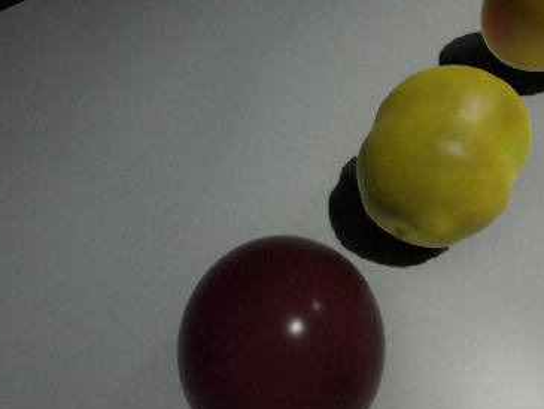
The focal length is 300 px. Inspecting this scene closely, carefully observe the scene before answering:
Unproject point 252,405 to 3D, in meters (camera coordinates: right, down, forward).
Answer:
(-0.003, 0.035, 0.054)

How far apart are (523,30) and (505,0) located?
0.048ft

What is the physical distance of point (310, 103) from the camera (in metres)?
0.163

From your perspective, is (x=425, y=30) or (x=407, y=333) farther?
(x=425, y=30)

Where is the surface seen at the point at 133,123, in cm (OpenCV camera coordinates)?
(-8.1, -4.9, 19.1)

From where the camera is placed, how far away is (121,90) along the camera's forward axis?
0.706 feet

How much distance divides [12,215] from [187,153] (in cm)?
9.2

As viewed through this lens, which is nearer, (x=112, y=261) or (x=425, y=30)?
(x=112, y=261)

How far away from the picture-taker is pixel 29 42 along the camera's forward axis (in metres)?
0.295

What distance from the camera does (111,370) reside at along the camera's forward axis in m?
0.112

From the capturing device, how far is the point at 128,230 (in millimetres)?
146

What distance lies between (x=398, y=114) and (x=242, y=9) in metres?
0.214

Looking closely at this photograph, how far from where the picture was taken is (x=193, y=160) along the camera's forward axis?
0.528 ft

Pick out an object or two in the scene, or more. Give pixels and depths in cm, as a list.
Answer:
- yellow fruit [453, 175]: 7.1 cm
- dark purple plum [276, 360]: 5.3 cm

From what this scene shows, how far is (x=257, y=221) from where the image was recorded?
130mm

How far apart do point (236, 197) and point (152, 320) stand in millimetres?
58

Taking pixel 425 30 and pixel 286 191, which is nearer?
pixel 286 191

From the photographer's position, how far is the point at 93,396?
0.109 metres
